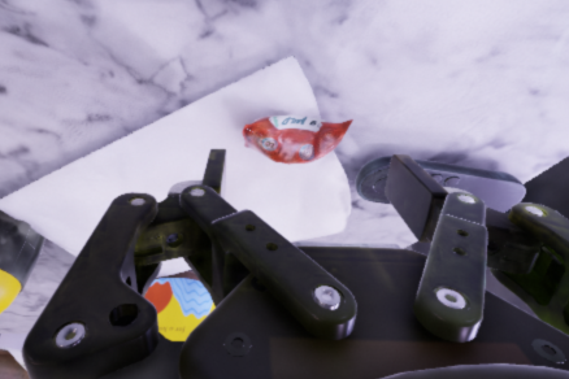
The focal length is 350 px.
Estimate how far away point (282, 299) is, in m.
0.075
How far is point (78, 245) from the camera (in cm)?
27.7
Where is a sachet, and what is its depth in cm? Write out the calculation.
Position in the image: (278, 138)
Opposite edges: (244, 139), (341, 139)
Apparent span = 341 - 244 = 97 px
Physical span: about 5.0 cm
Distance from the camera = focal length * physical span / apparent span = 350 * 5.0 / 97 = 18.0 cm
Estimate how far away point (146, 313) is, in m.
0.071
